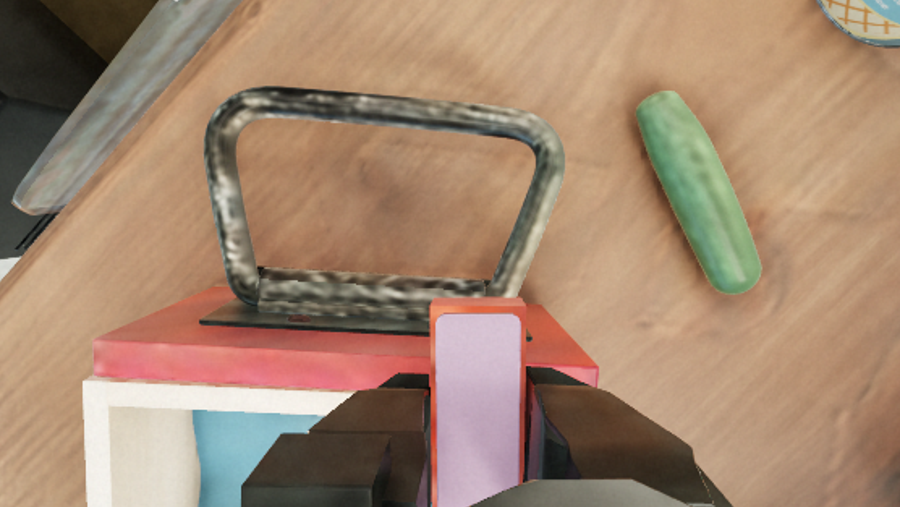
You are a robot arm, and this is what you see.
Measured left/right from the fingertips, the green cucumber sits 7.6 cm to the right.
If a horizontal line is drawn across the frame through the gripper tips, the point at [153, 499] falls below it.
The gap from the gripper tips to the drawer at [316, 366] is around 4.6 cm.
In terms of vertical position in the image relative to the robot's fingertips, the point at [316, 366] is further up.
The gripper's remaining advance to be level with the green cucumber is 9.9 cm.
